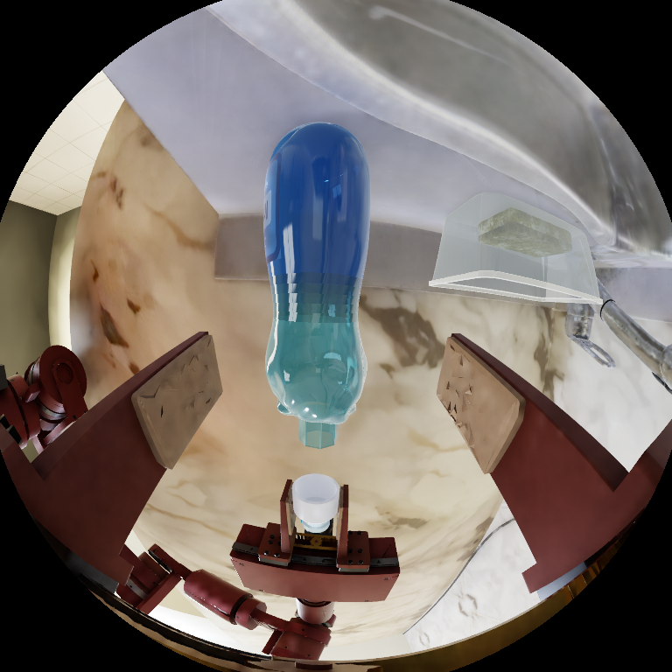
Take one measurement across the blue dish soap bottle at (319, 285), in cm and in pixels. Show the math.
Physical span: about 4.6 cm
Opposite edges: (270, 284), (361, 286)
Span in the image = sqrt((361 - 270)^2 + (286 - 284)^2) = 91 px
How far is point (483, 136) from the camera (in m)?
0.085
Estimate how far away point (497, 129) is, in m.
0.085
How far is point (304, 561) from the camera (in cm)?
13.5
